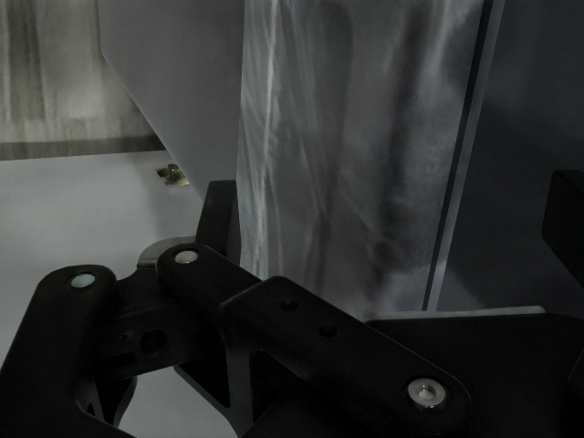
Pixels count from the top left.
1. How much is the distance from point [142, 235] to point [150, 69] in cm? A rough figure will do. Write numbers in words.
eighteen centimetres
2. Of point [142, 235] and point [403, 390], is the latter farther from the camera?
no
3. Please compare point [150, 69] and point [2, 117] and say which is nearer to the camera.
point [150, 69]
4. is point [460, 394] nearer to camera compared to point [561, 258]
yes
